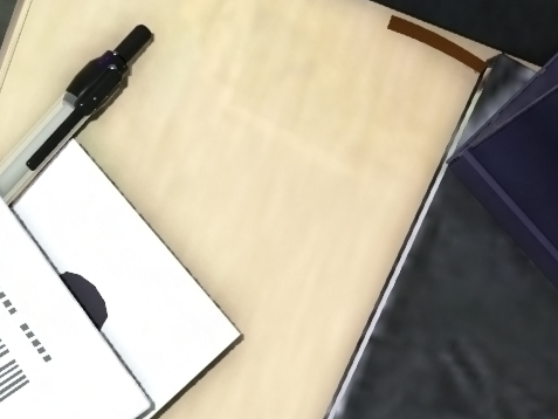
- the pen at (54, 124) distance from the point at (128, 370): 8.0 cm
- the point at (468, 288) depth estimate: 88.4 cm
- 3D distance between the dark notebook at (460, 318) and the point at (324, 19): 10.7 cm
- the point at (180, 87) depth value: 88.0 cm
- distance from camera to the point at (324, 19): 89.5 cm
